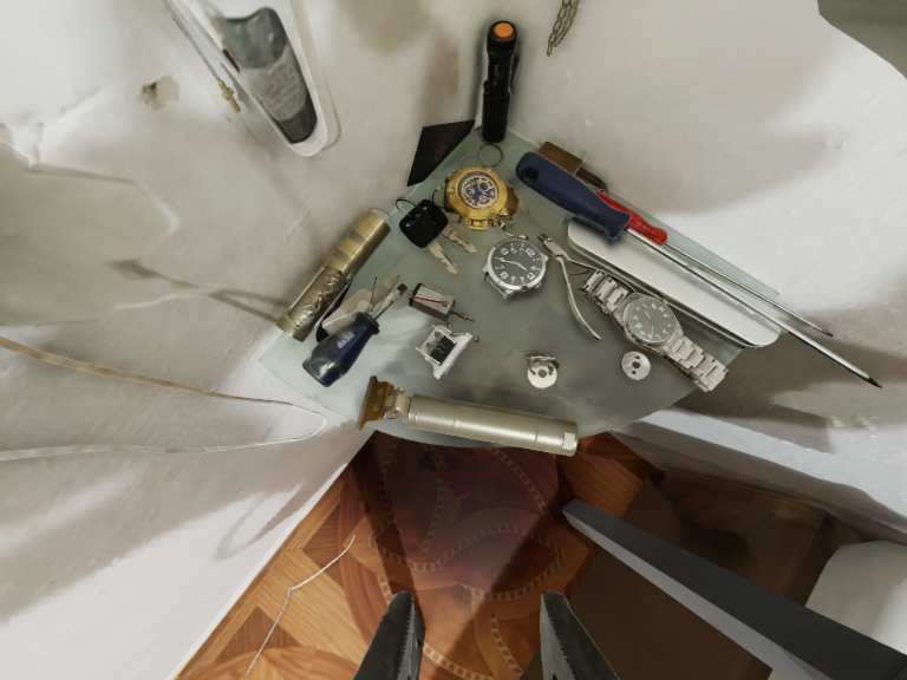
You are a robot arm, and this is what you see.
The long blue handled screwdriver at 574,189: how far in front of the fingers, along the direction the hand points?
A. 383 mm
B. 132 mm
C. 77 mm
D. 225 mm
D.
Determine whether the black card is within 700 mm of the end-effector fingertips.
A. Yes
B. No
A.
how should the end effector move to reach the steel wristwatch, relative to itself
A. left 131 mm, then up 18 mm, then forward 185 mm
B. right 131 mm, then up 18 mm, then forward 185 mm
B.
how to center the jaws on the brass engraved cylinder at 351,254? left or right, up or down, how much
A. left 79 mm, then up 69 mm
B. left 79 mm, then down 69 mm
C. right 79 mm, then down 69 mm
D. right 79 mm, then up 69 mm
A.
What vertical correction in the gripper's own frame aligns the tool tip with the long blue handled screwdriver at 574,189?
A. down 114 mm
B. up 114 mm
B.
